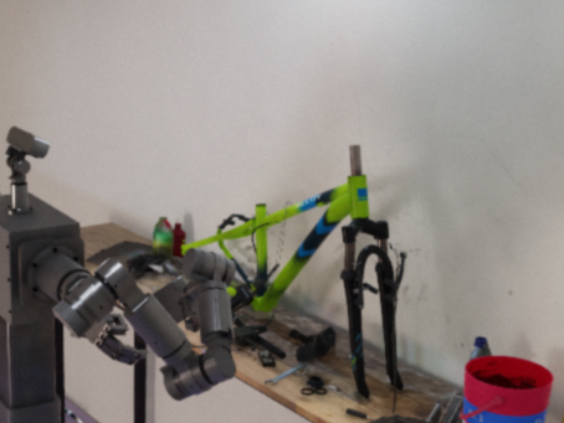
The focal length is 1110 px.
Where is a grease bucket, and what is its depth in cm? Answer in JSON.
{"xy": [492, 391], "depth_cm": 255.6}
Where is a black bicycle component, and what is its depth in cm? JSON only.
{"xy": [252, 336], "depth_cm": 323.4}
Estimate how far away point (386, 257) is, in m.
2.927
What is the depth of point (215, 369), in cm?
233.7
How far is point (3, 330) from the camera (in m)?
2.668
